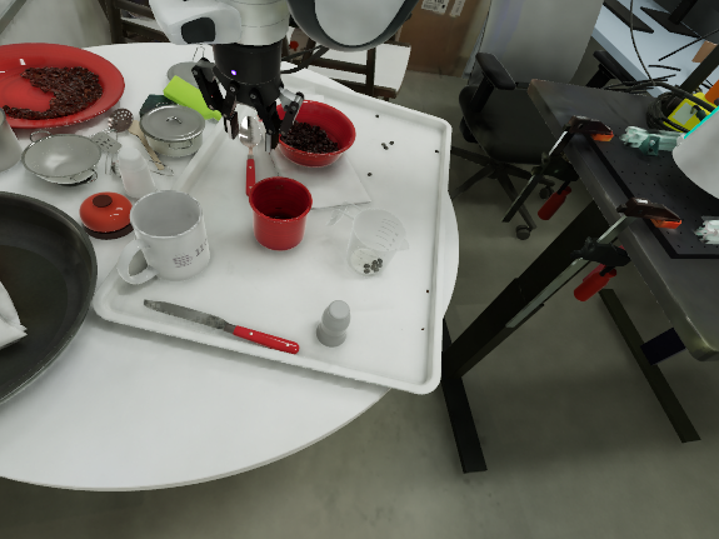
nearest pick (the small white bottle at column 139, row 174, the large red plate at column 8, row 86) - the small white bottle
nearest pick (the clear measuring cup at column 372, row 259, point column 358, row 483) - the clear measuring cup at column 372, row 259
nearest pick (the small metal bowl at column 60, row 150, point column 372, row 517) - the small metal bowl at column 60, row 150
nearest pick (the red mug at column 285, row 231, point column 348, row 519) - the red mug at column 285, row 231
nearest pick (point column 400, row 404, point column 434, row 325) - point column 434, row 325
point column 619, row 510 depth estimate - 119.6 cm
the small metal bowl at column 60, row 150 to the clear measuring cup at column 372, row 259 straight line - 51.8 cm
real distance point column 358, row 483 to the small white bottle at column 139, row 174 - 96.3 cm
